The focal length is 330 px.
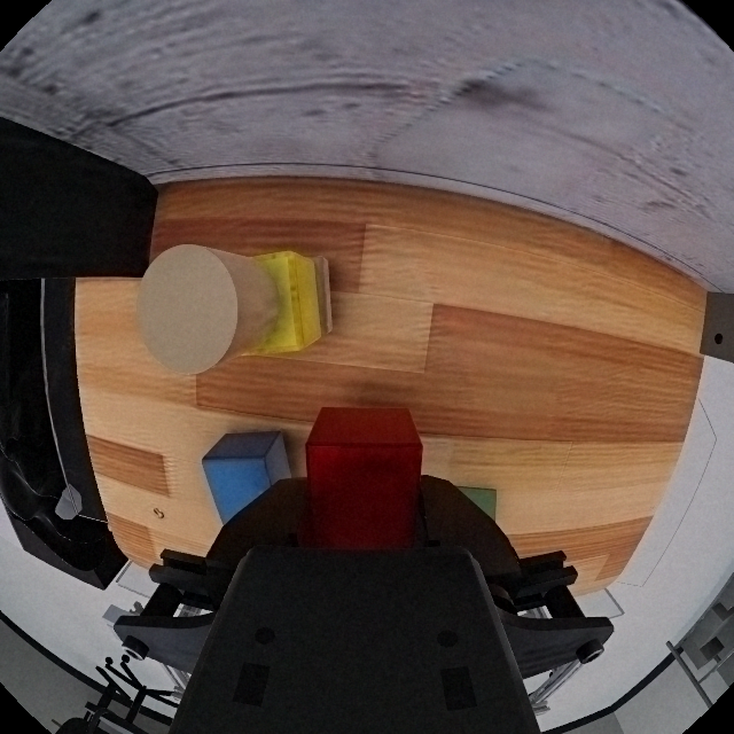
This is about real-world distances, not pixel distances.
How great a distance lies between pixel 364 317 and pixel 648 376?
16.3 cm

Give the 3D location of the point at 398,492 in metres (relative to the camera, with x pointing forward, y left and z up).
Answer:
(0.082, -0.008, -0.032)

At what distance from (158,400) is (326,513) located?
11.5cm

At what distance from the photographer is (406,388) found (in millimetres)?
143

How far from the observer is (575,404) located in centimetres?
14.5

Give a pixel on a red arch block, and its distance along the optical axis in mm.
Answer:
(382, 481), 81 mm

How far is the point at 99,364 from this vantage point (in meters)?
0.14

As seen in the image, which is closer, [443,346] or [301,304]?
[301,304]

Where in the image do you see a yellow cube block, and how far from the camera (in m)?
(288, 337), 0.094 m

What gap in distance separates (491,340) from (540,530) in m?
0.12

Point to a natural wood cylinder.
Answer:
(239, 294)

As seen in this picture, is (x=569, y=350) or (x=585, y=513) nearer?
(x=569, y=350)

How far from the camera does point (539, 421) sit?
14.7 cm

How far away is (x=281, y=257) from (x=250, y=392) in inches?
2.96

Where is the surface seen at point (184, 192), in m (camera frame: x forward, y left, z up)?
(0.124, 0.085, 0.081)

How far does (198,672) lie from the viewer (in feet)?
0.05

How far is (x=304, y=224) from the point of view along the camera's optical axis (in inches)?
5.05

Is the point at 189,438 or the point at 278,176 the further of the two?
the point at 189,438

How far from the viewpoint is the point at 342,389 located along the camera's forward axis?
5.64 inches

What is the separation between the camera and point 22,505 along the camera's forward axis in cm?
17.6

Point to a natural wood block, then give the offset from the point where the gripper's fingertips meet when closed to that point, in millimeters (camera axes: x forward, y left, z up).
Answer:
(321,264), offset (14, 16, 81)
